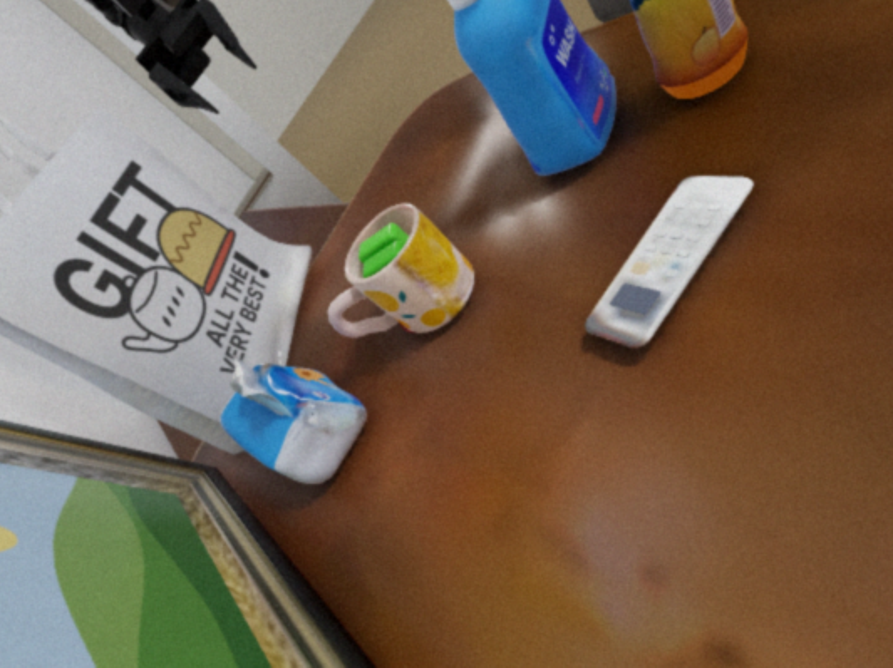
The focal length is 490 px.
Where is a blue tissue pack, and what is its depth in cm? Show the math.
Location: (315, 424)
Edge pixels: (233, 389), (349, 447)
Size in the image = √((349 − 233)² + (447 − 389)²) = 130 px
Physical size ≈ 12.8 cm
Distance from the camera = focal length × physical size / size in the image = 490 × 12.8 / 130 = 48.2 cm
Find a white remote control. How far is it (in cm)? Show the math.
Location: (692, 210)
Edge pixels: (611, 339), (721, 177)
Size in the image = √((721 − 611)² + (339 − 177)²) = 196 px
Physical size ≈ 14.1 cm
Distance from the camera = focal length × physical size / size in the image = 490 × 14.1 / 196 = 35.2 cm
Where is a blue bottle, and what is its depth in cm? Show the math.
Location: (548, 124)
Edge pixels: (491, 97), (582, 38)
Size in the image = √((582 − 491)² + (97 − 38)²) = 108 px
Physical size ≈ 10.0 cm
Distance from the camera = focal length × physical size / size in the image = 490 × 10.0 / 108 = 45.4 cm
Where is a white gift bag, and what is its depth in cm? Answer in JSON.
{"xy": [119, 230], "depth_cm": 57.5}
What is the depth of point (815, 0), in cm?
39.3
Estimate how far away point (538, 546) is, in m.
0.319
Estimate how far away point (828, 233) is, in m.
0.298
